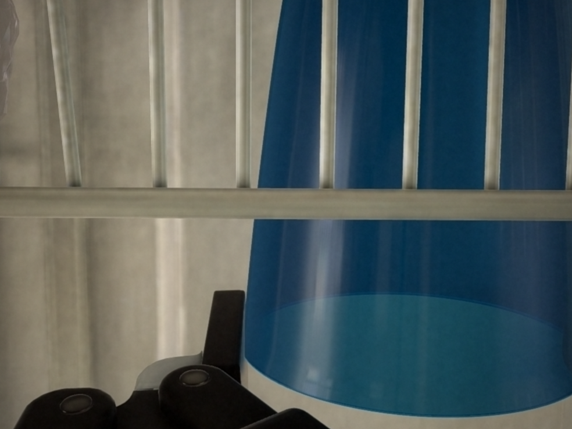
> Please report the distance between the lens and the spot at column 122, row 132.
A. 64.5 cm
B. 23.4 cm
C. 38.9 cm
B
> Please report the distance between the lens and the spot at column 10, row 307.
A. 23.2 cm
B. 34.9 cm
A
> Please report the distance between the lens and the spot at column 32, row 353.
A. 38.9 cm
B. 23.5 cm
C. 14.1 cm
B
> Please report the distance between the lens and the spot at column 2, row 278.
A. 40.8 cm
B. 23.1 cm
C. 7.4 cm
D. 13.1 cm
B
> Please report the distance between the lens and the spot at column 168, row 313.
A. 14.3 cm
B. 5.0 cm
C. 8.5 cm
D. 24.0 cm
D
